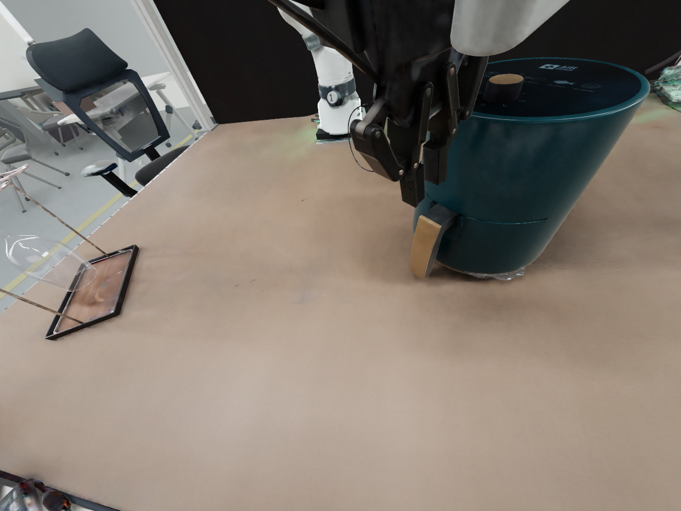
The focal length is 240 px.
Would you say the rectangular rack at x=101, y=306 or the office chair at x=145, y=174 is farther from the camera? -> Looks like the office chair.
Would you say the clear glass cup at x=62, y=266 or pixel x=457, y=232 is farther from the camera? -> Looks like the clear glass cup at x=62, y=266.
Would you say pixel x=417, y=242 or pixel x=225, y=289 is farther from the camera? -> Looks like pixel x=225, y=289.
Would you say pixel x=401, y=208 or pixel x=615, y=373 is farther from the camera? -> Looks like pixel x=401, y=208.
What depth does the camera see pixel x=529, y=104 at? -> It's 9.7 in away.
